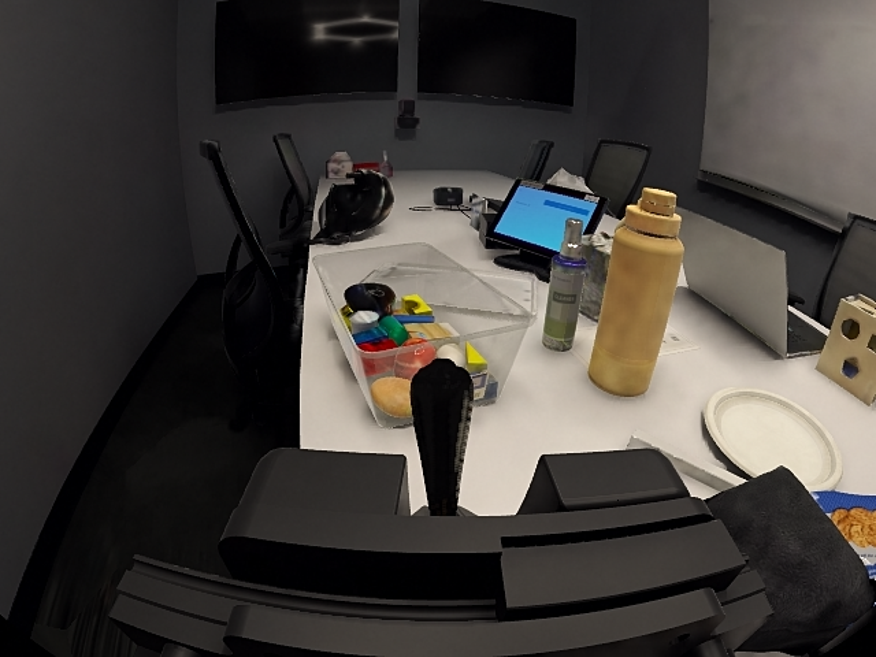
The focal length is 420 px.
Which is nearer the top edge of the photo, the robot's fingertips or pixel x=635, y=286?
Pixel x=635, y=286.
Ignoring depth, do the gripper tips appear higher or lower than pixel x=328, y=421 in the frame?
Lower.
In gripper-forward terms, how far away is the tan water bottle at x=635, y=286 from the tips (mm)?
~313 mm.
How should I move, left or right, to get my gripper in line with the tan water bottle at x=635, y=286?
Right.
